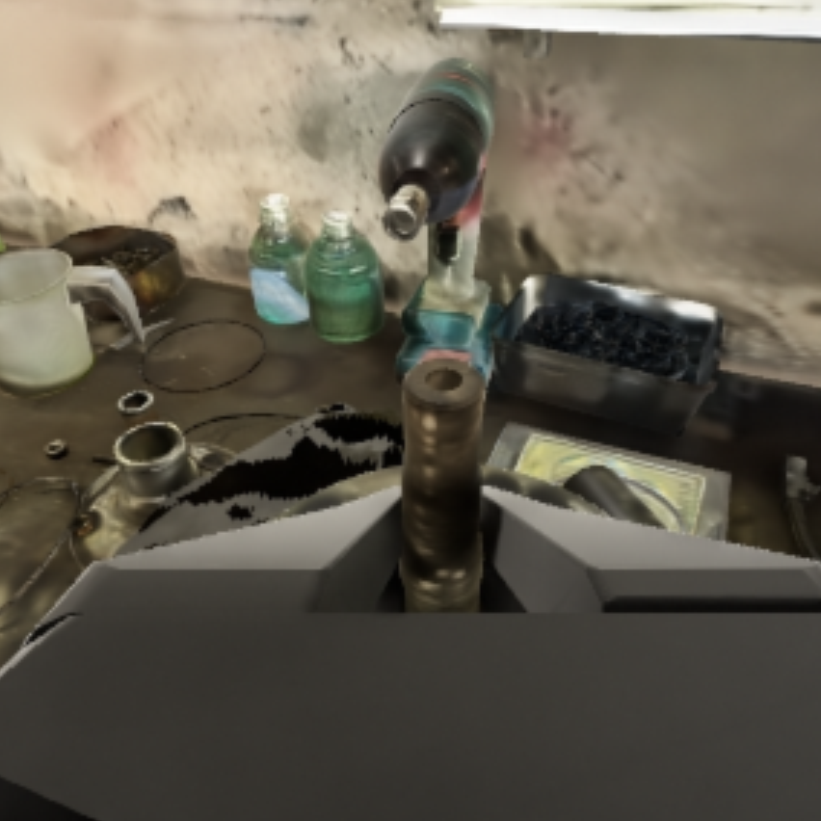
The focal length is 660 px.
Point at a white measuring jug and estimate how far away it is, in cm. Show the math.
Location: (53, 351)
Endpoints: (8, 249), (83, 375)
Size in the image = √((83 − 8)² + (375 − 249)²) = 147 px
Physical size ≈ 11.3 cm
Distance = focal length × physical size ÷ size in the image = 660 × 11.3 ÷ 147 = 50.7 cm
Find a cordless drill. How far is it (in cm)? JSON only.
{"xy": [432, 111], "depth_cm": 35.6}
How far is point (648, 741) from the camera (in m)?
0.04
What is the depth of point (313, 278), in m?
0.53
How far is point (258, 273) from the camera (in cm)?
56.3
